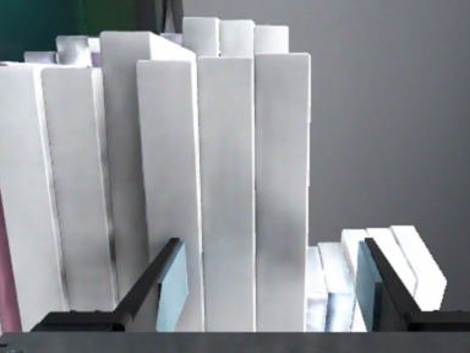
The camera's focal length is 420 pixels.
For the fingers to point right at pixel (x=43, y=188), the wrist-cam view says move up.
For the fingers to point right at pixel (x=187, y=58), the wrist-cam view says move up.
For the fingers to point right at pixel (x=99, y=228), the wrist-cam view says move up.
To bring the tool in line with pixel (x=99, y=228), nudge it left.
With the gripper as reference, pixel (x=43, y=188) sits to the left.
